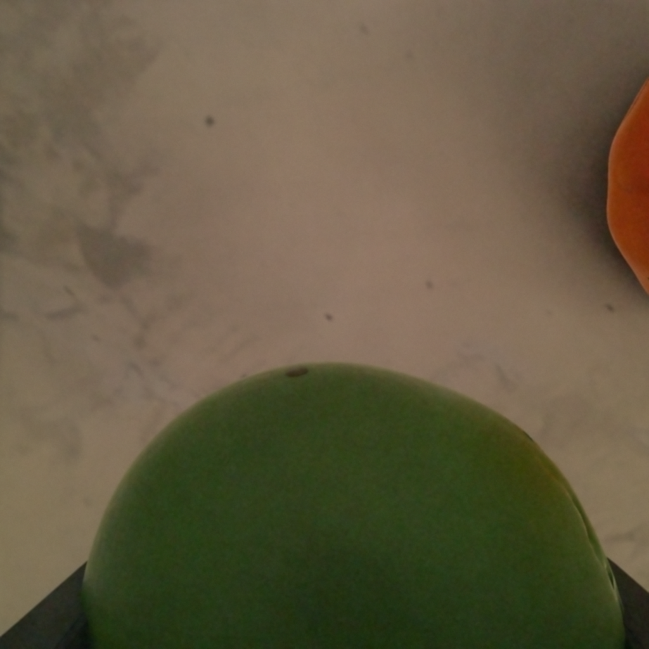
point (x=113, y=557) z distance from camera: 3 inches.
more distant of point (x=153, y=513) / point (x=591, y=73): Point (x=591, y=73).
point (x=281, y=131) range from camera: 8 inches.
